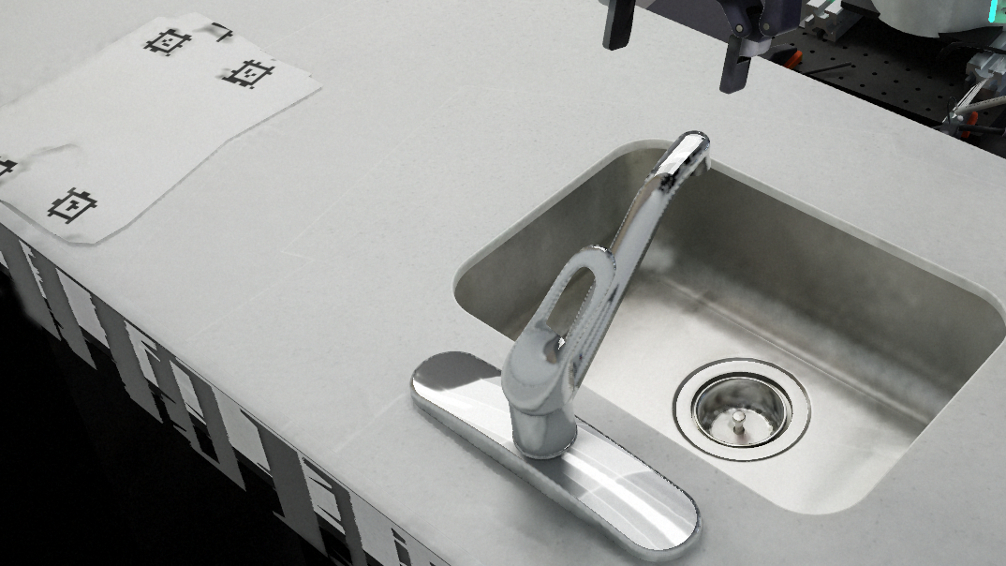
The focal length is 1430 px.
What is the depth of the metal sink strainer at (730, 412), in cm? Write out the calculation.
True span ≈ 7.8 cm
Endpoints: (694, 412), (786, 412)
Span in pixels = 786 - 694 = 92 px
Depth = focal length · true span / span in pixels = 1430 · 7.8 / 92 = 121.2 cm
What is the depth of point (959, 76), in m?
1.532
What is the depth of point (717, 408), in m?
1.252
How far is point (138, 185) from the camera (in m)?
1.256
